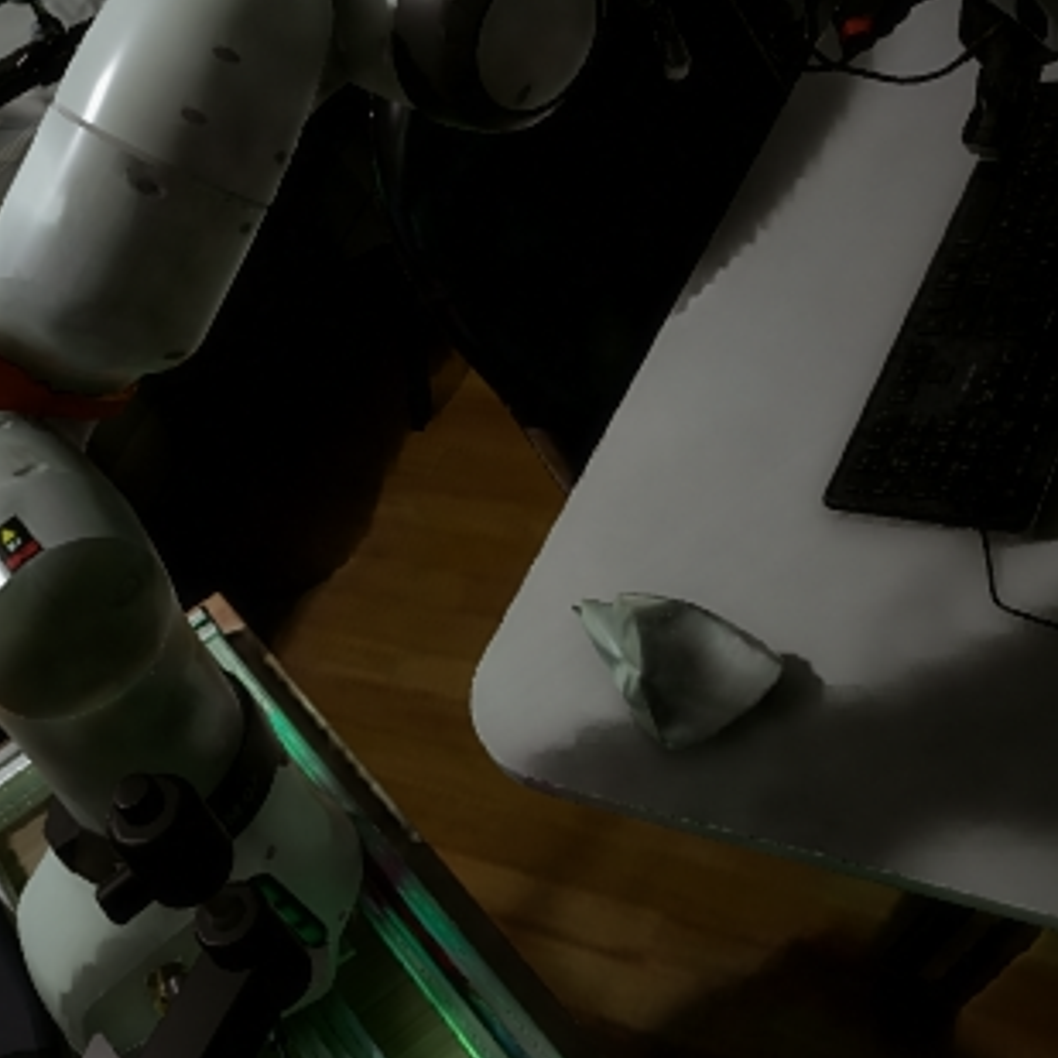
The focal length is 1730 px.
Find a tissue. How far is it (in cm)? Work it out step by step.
Pixel: (672, 696)
Edges: (652, 596), (729, 724)
Span in the image = √((729 - 652)² + (724 - 596)²) = 149 px
True span ≈ 9.0 cm
Depth = focal length · true span / span in the image = 1730 · 9.0 / 149 = 104.5 cm
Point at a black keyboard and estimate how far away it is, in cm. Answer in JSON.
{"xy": [936, 457], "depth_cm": 112.2}
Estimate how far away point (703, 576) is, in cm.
115.0
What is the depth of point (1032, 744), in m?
0.976
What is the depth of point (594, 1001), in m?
1.748
